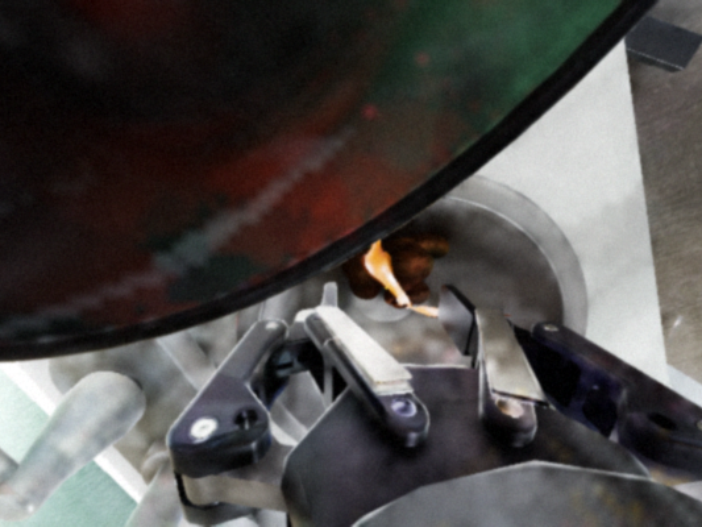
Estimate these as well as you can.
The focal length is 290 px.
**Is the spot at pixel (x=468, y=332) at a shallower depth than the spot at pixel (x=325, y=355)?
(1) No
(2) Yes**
1

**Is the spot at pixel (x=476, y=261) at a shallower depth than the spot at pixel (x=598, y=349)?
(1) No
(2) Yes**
1

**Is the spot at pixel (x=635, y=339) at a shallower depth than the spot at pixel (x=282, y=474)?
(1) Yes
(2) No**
2

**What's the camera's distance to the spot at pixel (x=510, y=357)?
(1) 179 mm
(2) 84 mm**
2

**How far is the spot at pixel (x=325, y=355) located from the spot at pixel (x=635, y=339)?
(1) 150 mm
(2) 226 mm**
1

